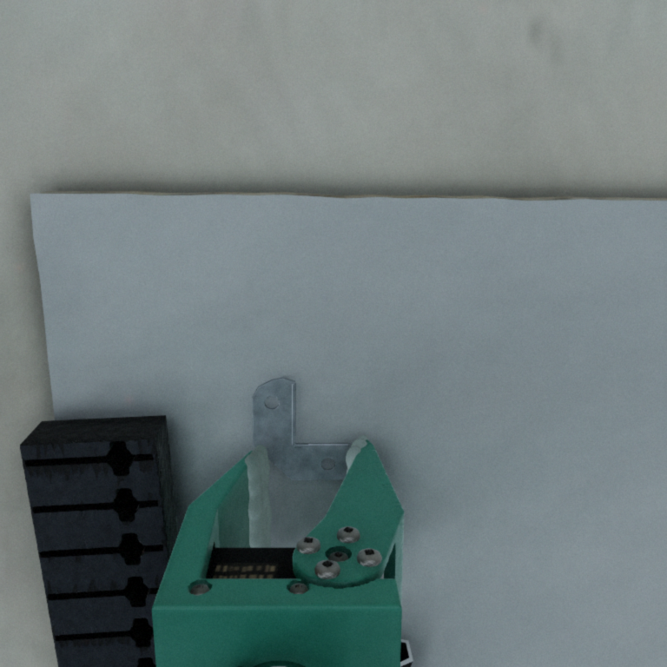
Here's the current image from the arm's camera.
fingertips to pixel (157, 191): 108 millimetres
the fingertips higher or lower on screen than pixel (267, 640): Higher
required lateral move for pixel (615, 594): Right
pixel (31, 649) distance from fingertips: 129 millimetres
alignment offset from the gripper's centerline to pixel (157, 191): Left by 50 millimetres and up by 95 millimetres
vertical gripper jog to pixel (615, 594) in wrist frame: Down by 44 millimetres
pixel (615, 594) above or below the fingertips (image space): Below
